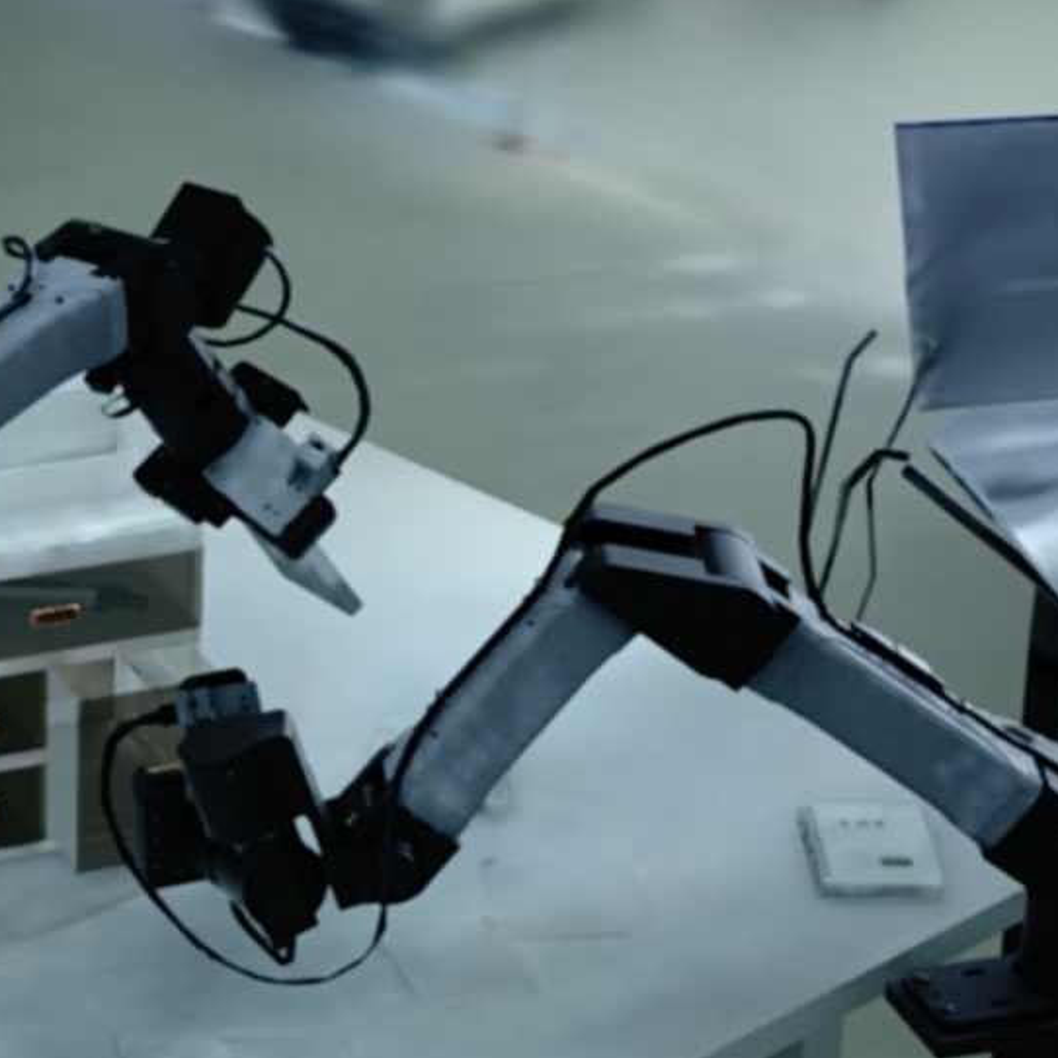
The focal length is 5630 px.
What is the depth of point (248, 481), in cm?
337.5
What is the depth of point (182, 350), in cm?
334.7
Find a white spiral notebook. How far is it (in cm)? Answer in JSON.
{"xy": [893, 855], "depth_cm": 365.7}
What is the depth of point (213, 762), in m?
3.390
